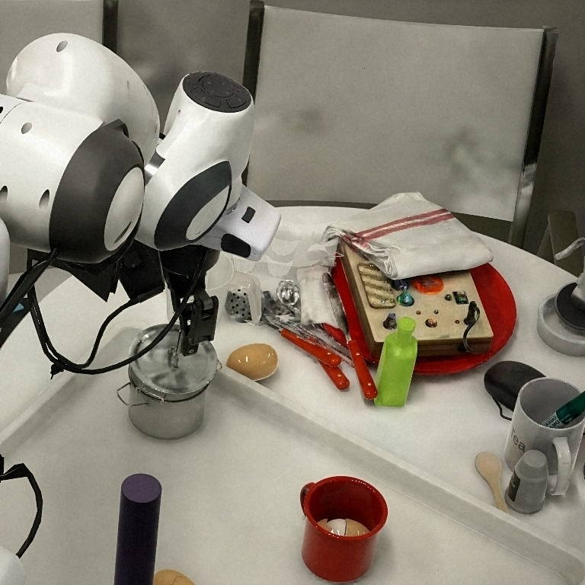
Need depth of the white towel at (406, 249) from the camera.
2.6 m
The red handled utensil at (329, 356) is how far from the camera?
2.5 m
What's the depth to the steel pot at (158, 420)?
2.4 m
